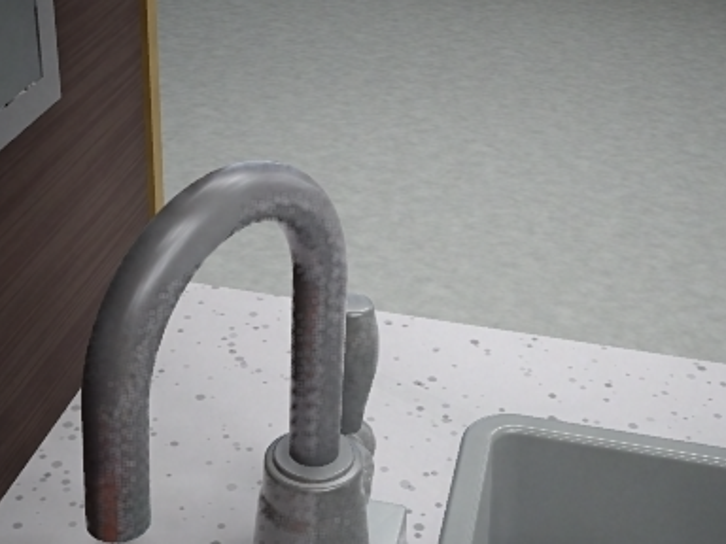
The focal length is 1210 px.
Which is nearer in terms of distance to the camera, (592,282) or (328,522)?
(328,522)

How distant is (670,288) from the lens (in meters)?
1.845

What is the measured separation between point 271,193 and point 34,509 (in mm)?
225

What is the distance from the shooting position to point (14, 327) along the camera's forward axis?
18.45 inches

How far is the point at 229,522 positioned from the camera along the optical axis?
1.558 feet

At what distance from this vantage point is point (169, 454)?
20.03 inches

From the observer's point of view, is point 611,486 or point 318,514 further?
point 611,486

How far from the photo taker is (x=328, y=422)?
381 mm

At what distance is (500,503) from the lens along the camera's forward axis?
0.541 metres

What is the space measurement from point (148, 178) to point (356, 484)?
9.89 inches

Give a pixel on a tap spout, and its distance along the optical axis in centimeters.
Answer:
(316, 420), 38.0 centimeters

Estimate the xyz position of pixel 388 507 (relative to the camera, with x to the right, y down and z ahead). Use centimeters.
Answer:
(1.0, 9.0, 46.2)

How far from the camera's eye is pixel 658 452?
0.522 m

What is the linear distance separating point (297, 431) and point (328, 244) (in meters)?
0.071

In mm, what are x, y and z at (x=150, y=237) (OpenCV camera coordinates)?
(-51, -8, 291)

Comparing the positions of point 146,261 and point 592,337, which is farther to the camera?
point 592,337

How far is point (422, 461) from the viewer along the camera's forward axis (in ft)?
1.681

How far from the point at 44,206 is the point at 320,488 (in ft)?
0.574
